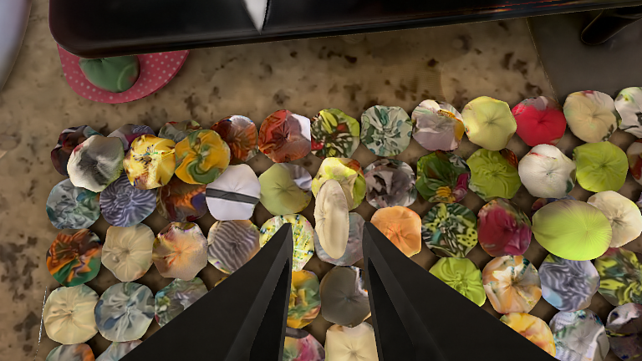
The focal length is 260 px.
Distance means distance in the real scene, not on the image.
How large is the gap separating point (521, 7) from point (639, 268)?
0.177 m

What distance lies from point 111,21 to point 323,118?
11.8 cm

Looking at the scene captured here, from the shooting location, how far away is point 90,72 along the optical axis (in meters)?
0.171

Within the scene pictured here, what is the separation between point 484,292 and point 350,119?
0.140 metres

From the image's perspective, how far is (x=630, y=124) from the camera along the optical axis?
17.3 cm

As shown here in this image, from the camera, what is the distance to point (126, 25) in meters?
0.120

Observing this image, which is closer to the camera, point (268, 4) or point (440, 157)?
point (268, 4)

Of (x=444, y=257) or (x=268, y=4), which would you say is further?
(x=444, y=257)

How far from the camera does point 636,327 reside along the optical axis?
157mm

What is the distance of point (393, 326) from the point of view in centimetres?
9.0

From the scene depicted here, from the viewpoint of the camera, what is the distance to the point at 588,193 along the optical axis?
17.4 centimetres

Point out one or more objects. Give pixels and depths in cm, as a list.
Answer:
- lime fabric yo-yo (557, 235): 14.4 cm

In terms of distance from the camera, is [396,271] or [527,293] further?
[527,293]

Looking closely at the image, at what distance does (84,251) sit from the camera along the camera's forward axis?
0.545ft

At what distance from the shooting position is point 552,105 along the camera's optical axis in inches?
6.89

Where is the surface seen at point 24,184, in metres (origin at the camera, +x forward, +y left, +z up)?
(0.179, 0.205, -0.003)

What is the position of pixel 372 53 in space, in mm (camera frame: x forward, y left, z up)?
(188, -37, 92)

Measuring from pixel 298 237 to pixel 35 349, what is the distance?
184 millimetres
